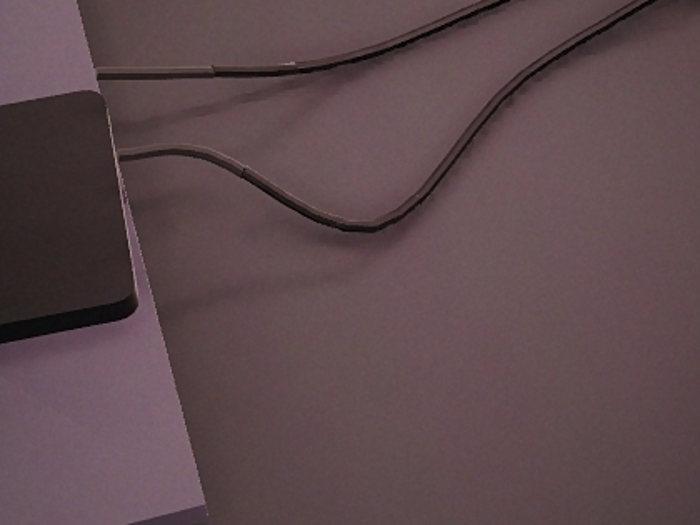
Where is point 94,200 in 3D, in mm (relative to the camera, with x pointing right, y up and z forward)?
(-89, 21, 1021)

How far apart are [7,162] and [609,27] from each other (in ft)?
0.735

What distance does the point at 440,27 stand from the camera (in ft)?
3.544

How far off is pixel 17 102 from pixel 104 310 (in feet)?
0.334

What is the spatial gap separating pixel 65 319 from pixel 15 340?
1.9cm

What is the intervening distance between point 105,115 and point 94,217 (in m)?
0.047

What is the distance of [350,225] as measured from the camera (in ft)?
3.319

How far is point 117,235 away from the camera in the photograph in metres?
1.010

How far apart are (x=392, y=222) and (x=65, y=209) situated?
4.47 inches

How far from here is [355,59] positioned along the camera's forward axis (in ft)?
3.515

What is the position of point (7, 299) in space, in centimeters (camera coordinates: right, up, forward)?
(-11.6, -1.2, 99.6)

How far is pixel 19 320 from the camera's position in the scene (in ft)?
3.247

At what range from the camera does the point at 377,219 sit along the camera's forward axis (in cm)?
101.8

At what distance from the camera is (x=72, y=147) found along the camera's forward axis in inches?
40.85

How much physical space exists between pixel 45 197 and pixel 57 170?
13 millimetres

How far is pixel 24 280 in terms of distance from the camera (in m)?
1.001

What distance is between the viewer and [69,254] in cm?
100.6

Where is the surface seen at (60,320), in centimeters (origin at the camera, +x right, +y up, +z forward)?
(-9.8, -2.0, 99.4)
